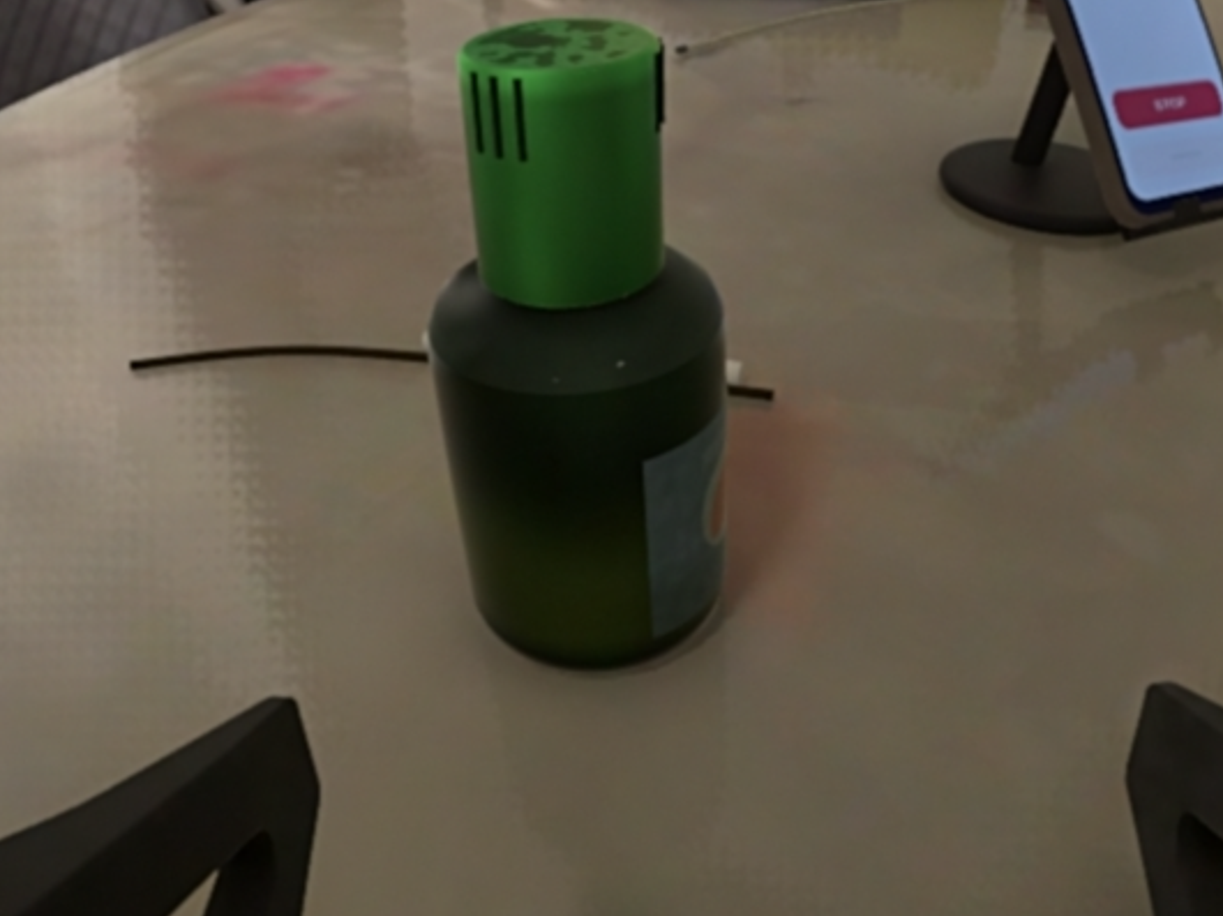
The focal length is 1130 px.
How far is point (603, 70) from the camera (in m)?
0.181
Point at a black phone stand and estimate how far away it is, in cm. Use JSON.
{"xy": [1069, 204], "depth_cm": 44.7}
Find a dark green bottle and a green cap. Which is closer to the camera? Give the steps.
Dark green bottle: pixel (626, 393), depth ≈ 20.4 cm
Green cap: pixel (538, 116), depth ≈ 18.2 cm
Depths: 18.2 < 20.4
Closer to the camera: green cap
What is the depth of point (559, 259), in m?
0.198
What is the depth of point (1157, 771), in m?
0.109
